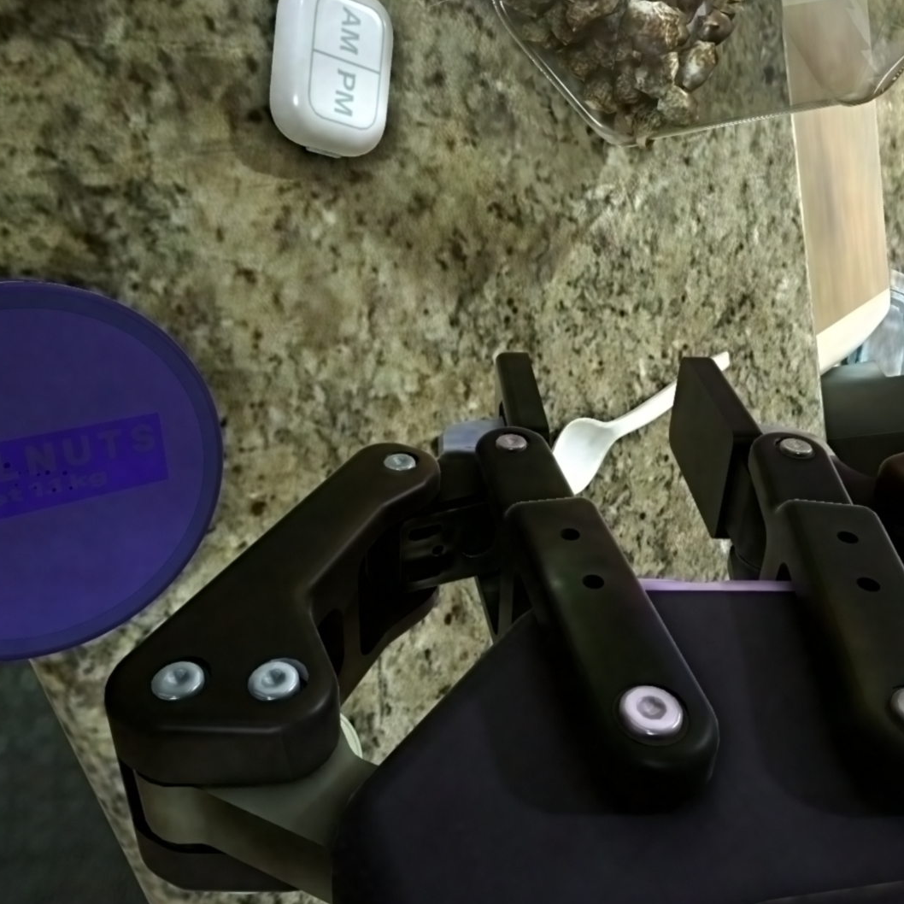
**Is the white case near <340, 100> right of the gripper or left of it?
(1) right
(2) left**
2

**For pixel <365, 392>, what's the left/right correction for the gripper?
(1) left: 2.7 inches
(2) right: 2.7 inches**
1

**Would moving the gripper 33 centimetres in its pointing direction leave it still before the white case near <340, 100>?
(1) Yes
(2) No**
2

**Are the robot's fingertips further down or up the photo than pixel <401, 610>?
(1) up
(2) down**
1

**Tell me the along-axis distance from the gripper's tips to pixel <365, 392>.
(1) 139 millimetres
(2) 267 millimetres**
1

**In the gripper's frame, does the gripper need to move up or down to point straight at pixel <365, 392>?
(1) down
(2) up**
1

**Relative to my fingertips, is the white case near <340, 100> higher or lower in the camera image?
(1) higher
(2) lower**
1

